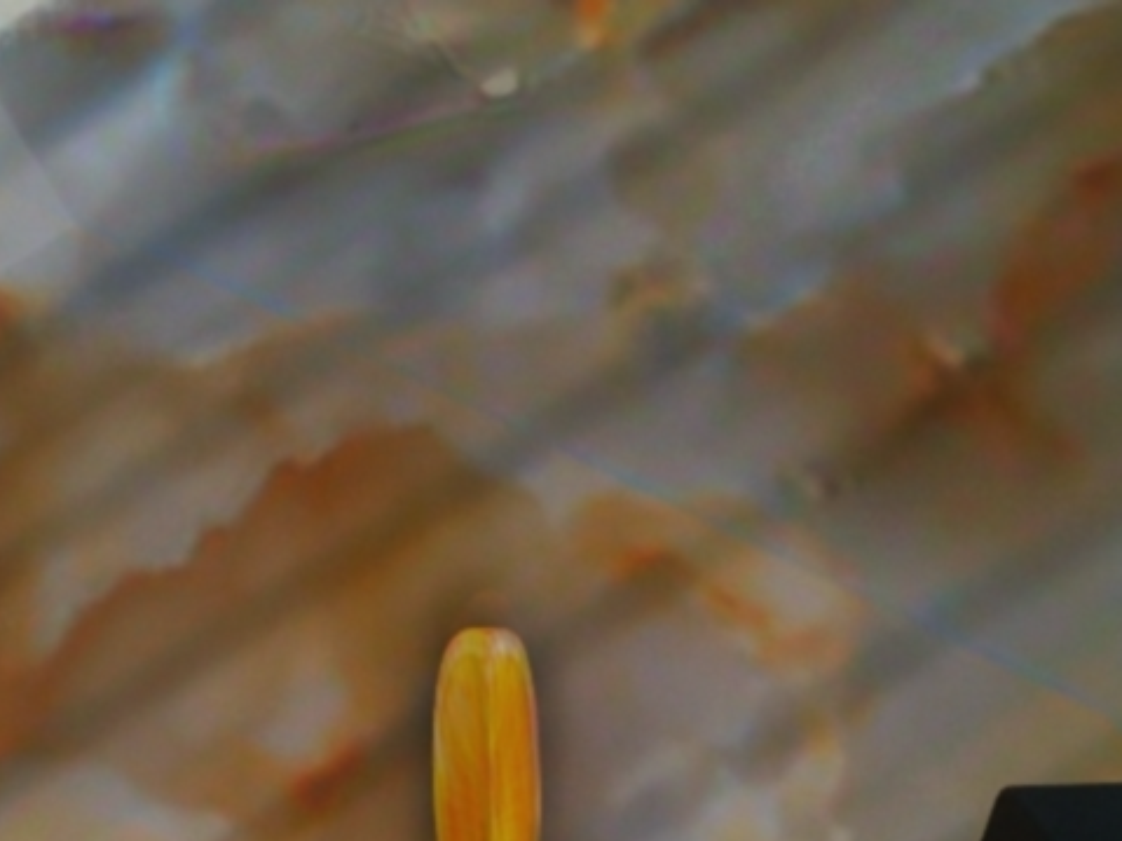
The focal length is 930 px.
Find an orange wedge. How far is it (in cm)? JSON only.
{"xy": [476, 718], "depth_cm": 17.4}
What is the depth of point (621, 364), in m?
0.203
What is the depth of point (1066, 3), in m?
0.204
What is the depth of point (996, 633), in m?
0.196
